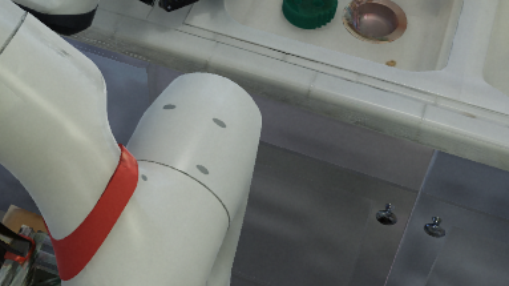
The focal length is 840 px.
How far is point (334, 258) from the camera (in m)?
1.58
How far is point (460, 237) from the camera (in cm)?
137.2
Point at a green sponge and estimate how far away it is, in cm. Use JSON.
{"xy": [312, 1], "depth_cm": 154.6}
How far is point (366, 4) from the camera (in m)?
1.59
